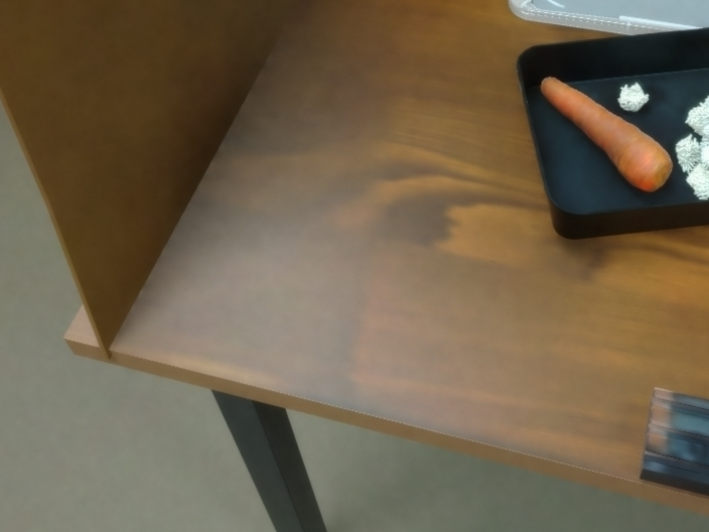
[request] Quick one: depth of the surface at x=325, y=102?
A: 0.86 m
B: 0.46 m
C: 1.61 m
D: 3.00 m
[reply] A
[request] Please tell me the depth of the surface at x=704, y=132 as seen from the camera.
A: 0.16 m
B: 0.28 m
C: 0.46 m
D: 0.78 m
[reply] D
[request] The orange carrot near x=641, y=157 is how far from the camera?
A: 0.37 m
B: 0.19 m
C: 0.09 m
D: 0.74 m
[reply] D
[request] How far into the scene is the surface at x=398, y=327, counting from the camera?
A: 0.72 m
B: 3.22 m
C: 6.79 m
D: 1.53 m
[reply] A
